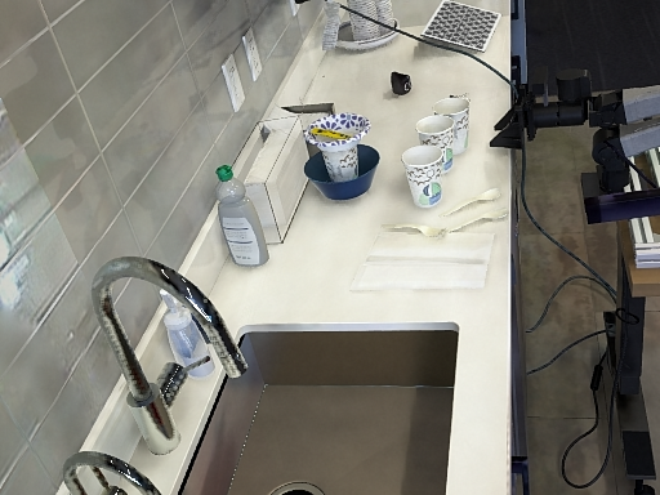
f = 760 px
**Question:** What distance separates the napkin holder near [293, 110] from the camera, in metres?
**Answer:** Depth: 1.95 metres.

**Question:** Check whether the white napkins near [437, 255] lies at a greater depth than the large chrome faucet near [99, 290]. (yes/no)
**Answer:** Yes.

**Question:** Of the faucet handle near [178, 371] and the point at [645, 353], which sits deeper in the scene?
**Answer:** It would be the point at [645, 353].

**Question:** Give me the depth of the dish soap bottle near [242, 252]. (in metres)
**Answer:** Around 1.57 metres.

**Question:** The purple patterned bowl near [353, 121] or the point at [447, 349], which one's closer?
**Answer:** The point at [447, 349] is in front.

